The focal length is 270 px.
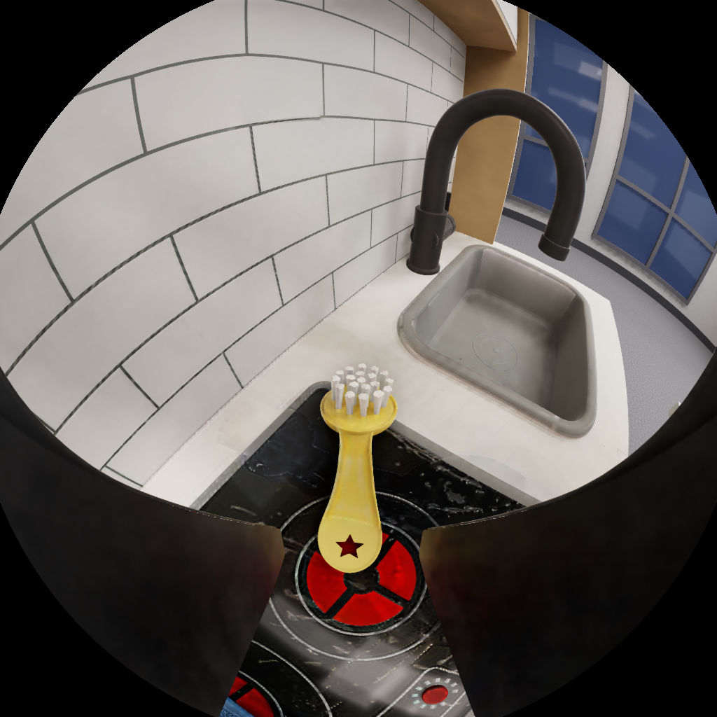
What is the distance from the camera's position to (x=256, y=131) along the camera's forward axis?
3.34 inches

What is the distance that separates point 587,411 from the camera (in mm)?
145

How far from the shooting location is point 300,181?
0.123 m

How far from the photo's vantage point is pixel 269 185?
0.359ft

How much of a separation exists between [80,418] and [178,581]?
0.114m

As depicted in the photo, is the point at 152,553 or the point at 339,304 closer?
the point at 152,553

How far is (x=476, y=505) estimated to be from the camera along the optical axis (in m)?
0.114

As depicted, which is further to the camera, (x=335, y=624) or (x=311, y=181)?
(x=311, y=181)

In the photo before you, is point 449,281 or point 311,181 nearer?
point 311,181

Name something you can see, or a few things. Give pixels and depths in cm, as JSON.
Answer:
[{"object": "yellow dish brush", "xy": [351, 496], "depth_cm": 11.3}]

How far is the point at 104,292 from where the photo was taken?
0.068m

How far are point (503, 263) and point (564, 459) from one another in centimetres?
26.8

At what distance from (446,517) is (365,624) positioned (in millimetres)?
67

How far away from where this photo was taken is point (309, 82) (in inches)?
3.29

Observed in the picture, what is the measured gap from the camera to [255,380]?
0.563 ft

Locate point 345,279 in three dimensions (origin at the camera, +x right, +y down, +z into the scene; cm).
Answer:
(-1.1, -6.5, 21.0)

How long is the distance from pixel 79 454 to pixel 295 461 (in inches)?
4.73

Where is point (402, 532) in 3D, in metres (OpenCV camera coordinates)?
(0.021, 0.084, 0.108)
